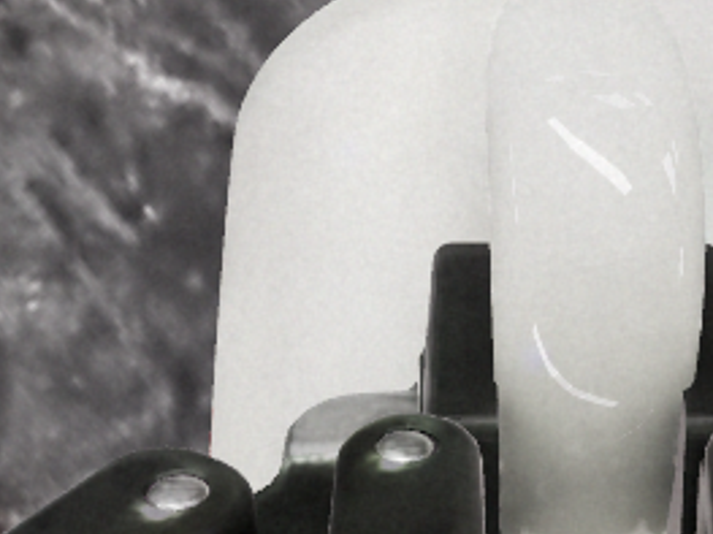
distance from camera to the surface at [581, 166], in m? 0.145m
Now find how far the surface at [348, 294] is from the surface at [546, 153]. Give it in m. 0.059m
Please tell me the depth of the surface at [348, 294] as seen from the camera. Give it in m. 0.201m
Which is at less depth: the surface at [546, 153] or the surface at [304, 58]? the surface at [546, 153]
Tell me the distance from the viewpoint to the surface at [660, 31]. Give it in m. 0.156m
Please give distance of the surface at [304, 58] from the surface at [519, 399]. Give it in m. 0.091m
Range to the surface at [497, 269], in m? 0.148m
